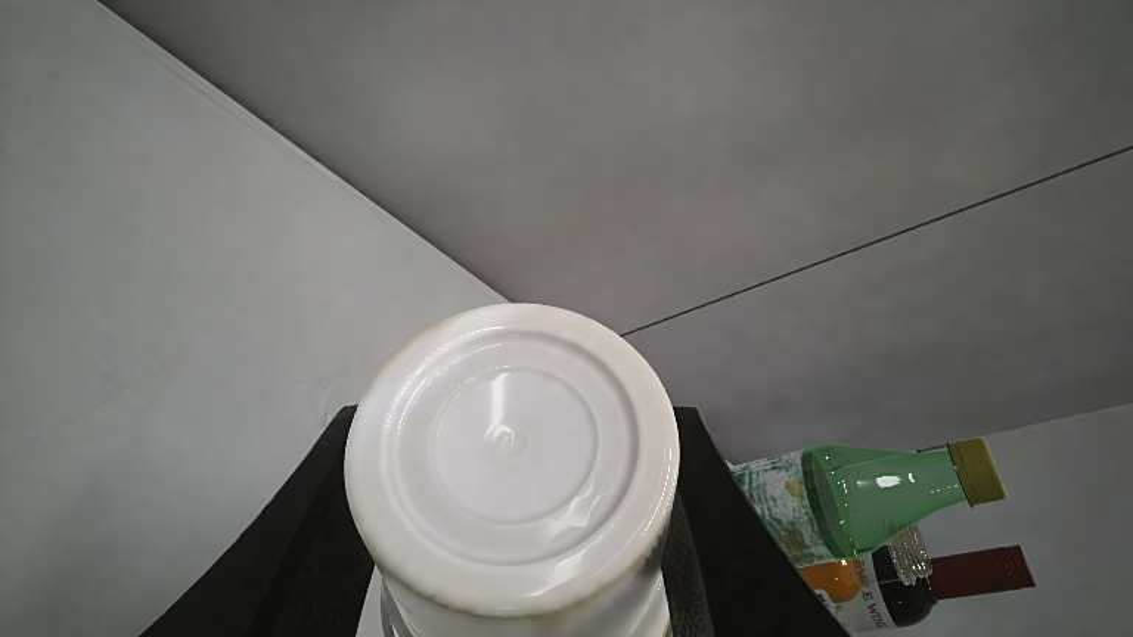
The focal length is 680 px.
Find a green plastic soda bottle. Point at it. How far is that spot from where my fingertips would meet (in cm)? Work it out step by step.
Where the fingertips would meet: at (520, 442), depth ≈ 12.3 cm
Green plastic soda bottle: at (823, 522), depth ≈ 35.1 cm
Ahead = object depth − fingertip depth = 35.1 − 12.3 = 22.8 cm
Right of the fingertips ≈ 14.2 cm
Down from the fingertips ≈ 8.3 cm
Straight-line distance = √(ahead² + right² + down²) = √(22.8² + 14.2² + 8.3²) = 28.1 cm
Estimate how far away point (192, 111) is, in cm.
30.5
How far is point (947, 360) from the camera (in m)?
0.579
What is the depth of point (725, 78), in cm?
33.3
